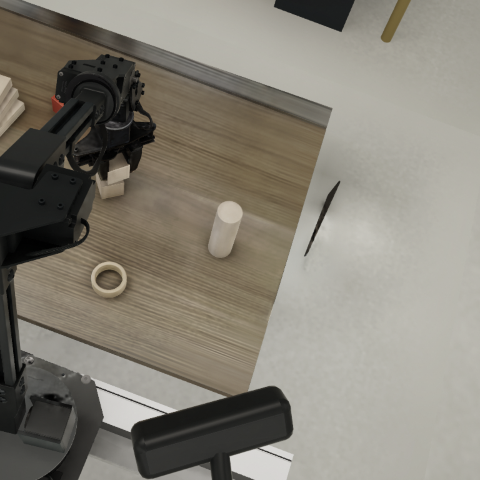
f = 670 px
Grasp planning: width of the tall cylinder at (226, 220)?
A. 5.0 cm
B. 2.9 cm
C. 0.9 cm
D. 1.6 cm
B. 2.9 cm
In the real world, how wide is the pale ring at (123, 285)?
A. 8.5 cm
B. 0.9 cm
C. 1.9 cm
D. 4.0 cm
D. 4.0 cm
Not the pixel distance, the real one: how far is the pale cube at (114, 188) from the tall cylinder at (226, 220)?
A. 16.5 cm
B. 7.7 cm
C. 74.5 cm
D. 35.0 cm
A. 16.5 cm
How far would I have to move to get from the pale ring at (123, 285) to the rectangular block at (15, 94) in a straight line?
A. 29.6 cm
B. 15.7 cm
A. 29.6 cm
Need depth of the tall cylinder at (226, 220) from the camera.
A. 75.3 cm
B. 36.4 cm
A. 75.3 cm
